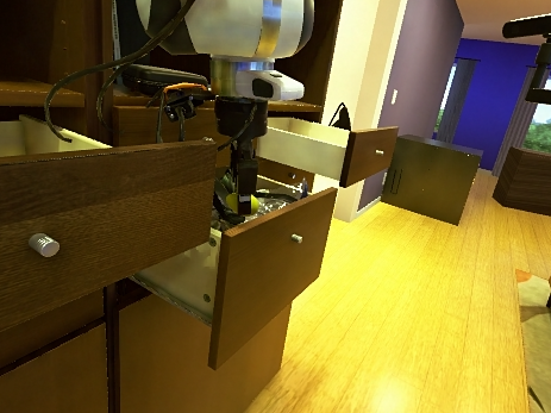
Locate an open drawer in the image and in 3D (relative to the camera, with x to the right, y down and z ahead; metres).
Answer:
[254, 268], at (-0.030, 0.092, 0.518)

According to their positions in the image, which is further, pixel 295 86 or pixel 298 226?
pixel 298 226

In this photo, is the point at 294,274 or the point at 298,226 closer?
the point at 298,226

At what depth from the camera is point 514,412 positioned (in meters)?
1.360

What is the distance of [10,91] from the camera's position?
0.416 metres

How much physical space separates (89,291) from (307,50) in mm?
956

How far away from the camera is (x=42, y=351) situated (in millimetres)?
532

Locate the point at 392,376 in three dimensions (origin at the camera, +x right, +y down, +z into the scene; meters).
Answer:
(0.520, 0.752, 1.476)

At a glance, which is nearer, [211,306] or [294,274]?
[211,306]

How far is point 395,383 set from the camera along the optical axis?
144.2 centimetres

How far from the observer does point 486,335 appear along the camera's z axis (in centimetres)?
180.7

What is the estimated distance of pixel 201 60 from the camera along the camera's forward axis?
83.7 cm

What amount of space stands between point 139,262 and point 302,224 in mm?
332

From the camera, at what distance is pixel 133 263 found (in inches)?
13.26

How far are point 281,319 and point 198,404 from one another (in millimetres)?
409

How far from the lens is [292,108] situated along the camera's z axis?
922 millimetres

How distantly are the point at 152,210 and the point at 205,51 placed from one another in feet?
0.577

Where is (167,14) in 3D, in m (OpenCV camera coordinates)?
(-0.096, -0.172, 0.310)
